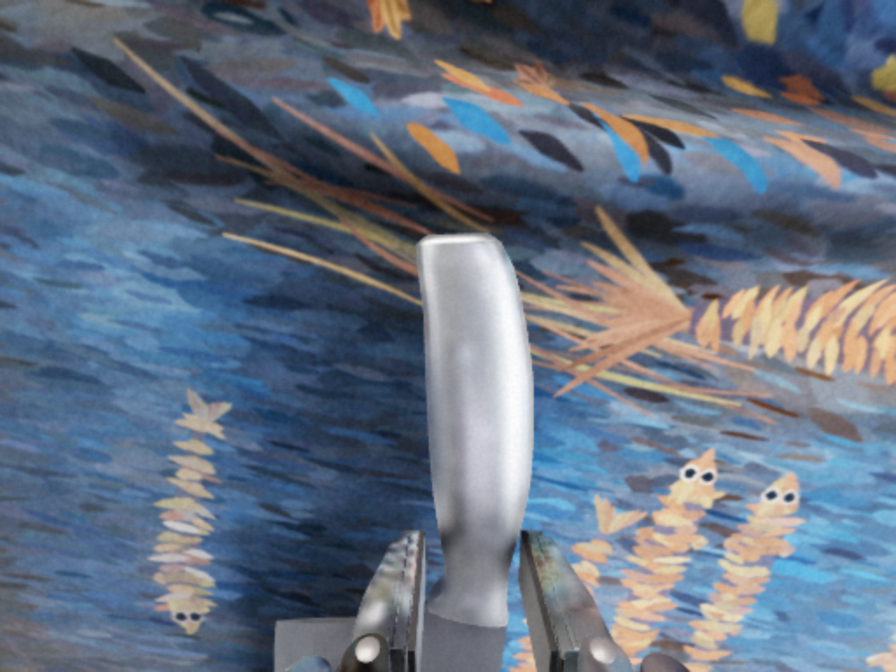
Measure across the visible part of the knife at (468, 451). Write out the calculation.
Actual span ≈ 2.8 cm
Edge pixels: (429, 452), (531, 451)
Span in pixels = √((531 - 429)² + (452 - 451)²) = 102 px
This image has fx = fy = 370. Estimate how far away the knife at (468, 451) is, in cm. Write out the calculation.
Depth = focal length · actual span / span in pixels = 370 · 2.8 / 102 = 10.2 cm
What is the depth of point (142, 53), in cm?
10.0
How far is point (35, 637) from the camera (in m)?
0.168
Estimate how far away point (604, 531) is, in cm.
15.6
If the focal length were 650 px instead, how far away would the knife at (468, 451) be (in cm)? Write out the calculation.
Depth = focal length · actual span / span in pixels = 650 · 2.8 / 102 = 17.8 cm
